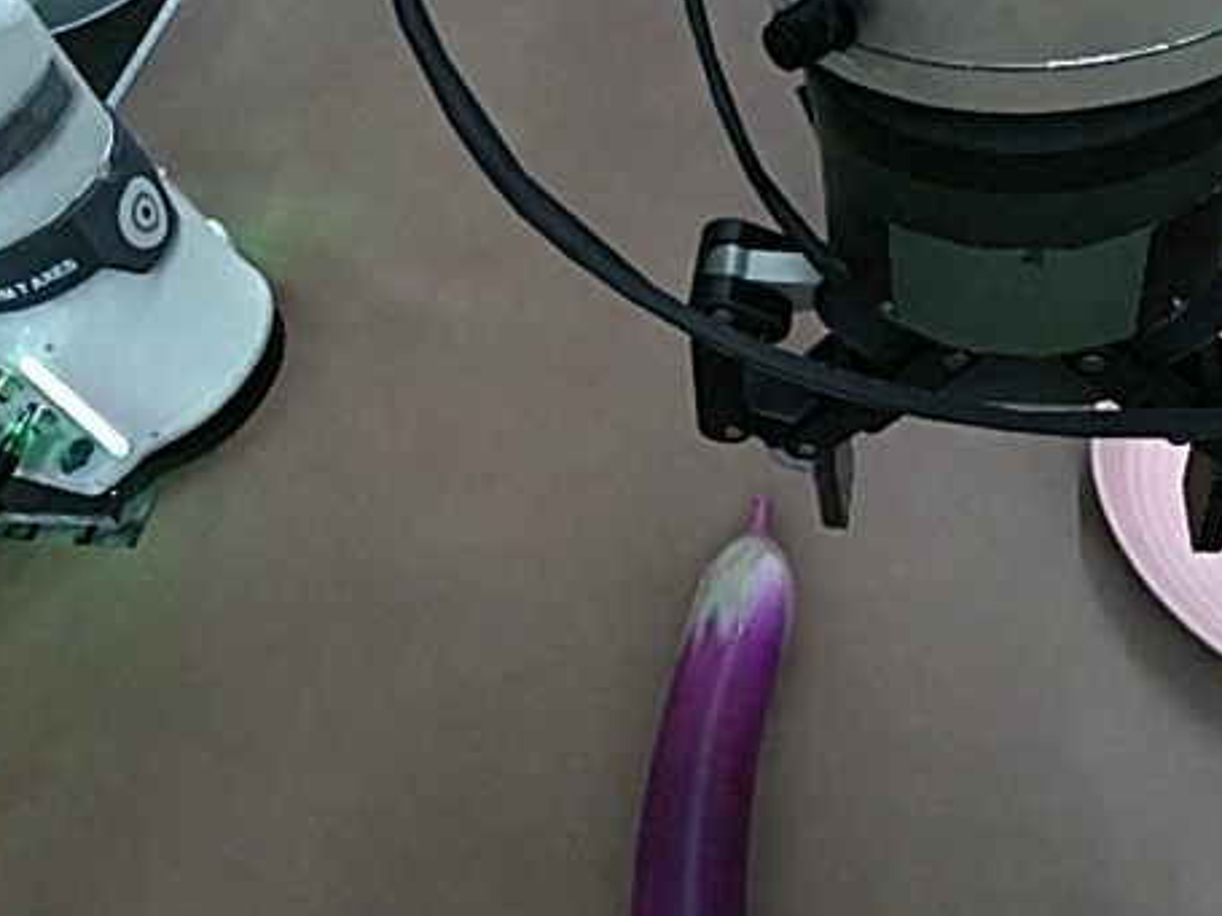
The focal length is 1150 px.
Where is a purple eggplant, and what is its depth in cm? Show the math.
Pixel: (675, 909)
Edge pixels: (631, 878), (748, 886)
Size in the image = sqrt((748 - 631)**2 + (886 - 878)**2) = 117 px
True size ~ 3.8 cm
Distance = focal length * true size / size in the image = 1150 * 3.8 / 117 = 37.4 cm
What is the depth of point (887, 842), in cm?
39.8
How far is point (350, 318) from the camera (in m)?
0.659
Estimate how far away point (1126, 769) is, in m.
0.388
